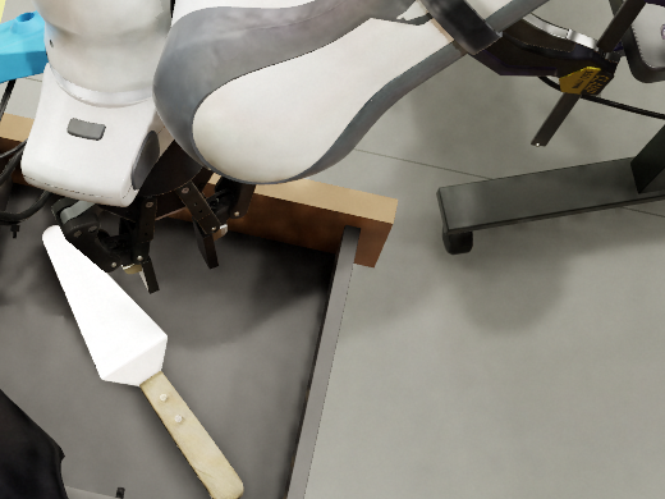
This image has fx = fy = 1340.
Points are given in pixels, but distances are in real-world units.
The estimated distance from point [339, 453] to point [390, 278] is 0.25 m.
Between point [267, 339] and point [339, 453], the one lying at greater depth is point [339, 453].
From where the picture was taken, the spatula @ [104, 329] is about 1.03 m away.
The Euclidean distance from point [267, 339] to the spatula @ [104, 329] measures 0.13 m.
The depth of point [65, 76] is 0.72 m.
